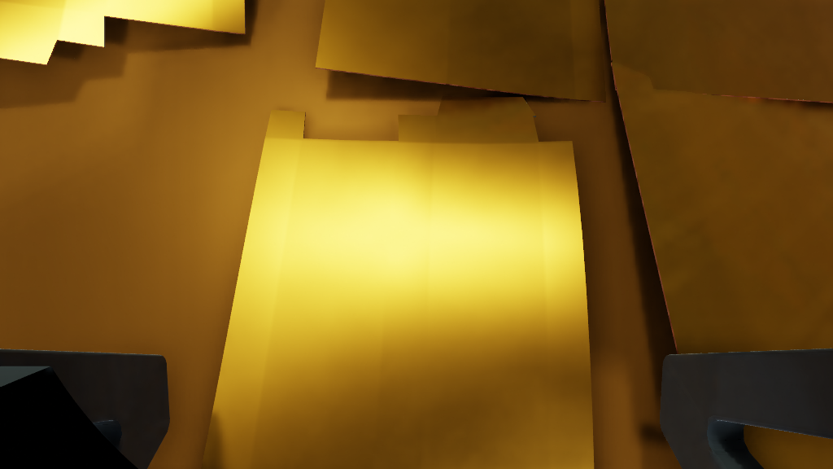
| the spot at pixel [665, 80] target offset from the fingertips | right by 2.7 inches, up by 2.6 inches and forward by 2.0 inches |
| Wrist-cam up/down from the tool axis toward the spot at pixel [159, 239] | up |
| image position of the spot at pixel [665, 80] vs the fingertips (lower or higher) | higher |
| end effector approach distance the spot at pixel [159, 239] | 1.4 inches |
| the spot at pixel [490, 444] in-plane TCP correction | right by 0.6 inches and down by 0.7 inches |
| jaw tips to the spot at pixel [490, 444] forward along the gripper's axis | 0.5 inches |
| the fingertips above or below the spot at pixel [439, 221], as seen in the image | below |
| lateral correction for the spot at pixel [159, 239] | left |
